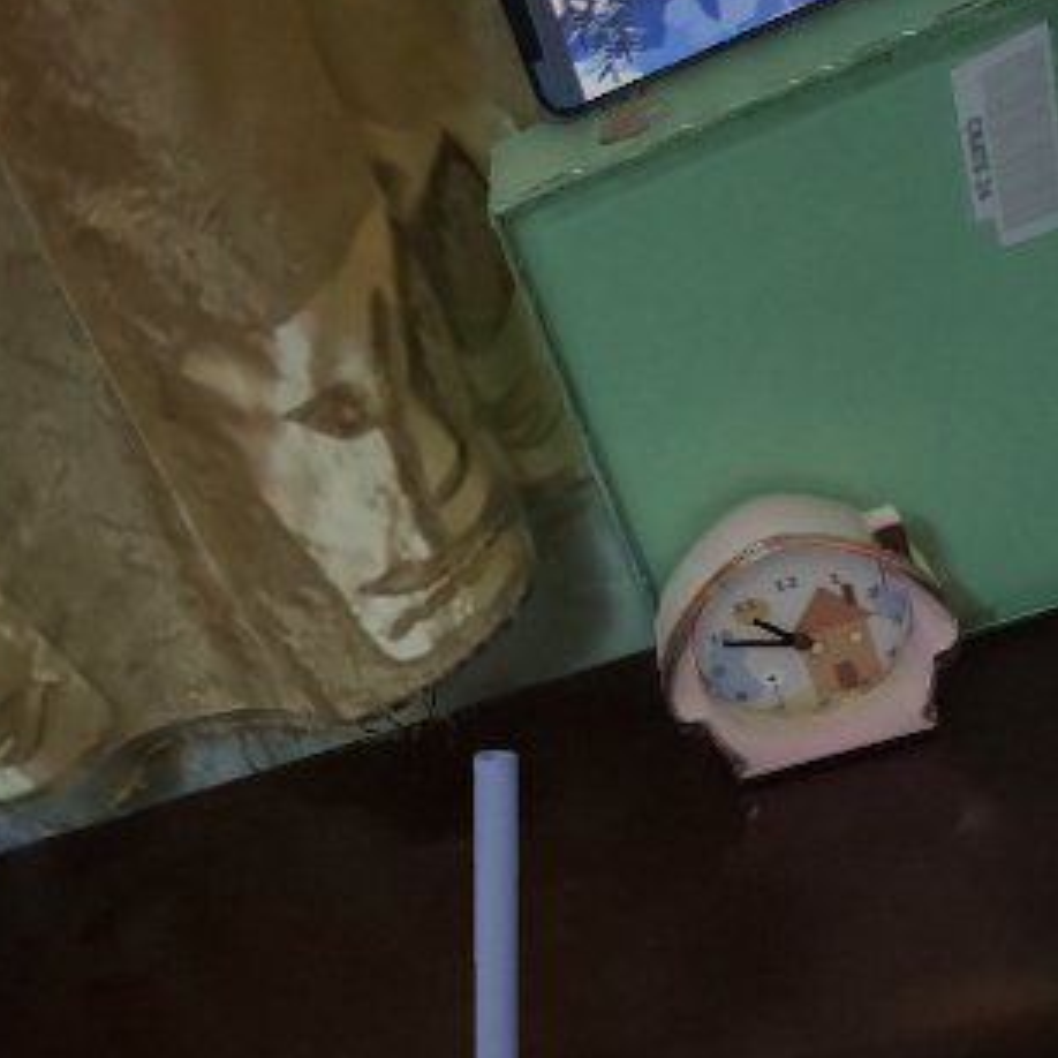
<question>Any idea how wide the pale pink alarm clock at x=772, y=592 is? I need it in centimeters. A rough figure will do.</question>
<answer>11 cm</answer>
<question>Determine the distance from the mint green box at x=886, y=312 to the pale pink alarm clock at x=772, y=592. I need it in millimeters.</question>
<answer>110 mm</answer>
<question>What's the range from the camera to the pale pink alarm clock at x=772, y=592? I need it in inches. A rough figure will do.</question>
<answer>16 in</answer>
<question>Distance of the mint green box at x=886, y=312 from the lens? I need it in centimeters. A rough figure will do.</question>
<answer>40 cm</answer>
